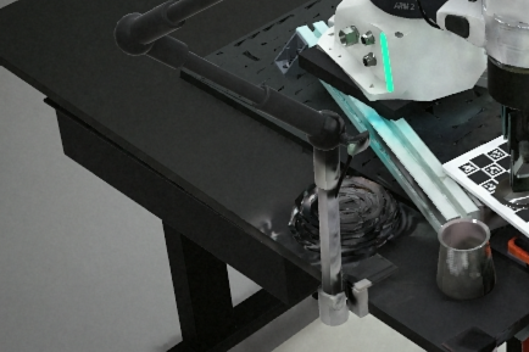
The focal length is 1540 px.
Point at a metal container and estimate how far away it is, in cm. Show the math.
Position in the image: (474, 274)
Edges: (466, 218), (466, 300)
Apparent size = 300 - 218 = 82 px
Actual size: about 8.6 cm
Distance from the camera = focal length * actual size / apparent size = 1540 * 8.6 / 82 = 161.5 cm
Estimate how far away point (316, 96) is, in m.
1.949
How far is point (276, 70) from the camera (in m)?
2.011
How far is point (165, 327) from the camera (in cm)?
278.8
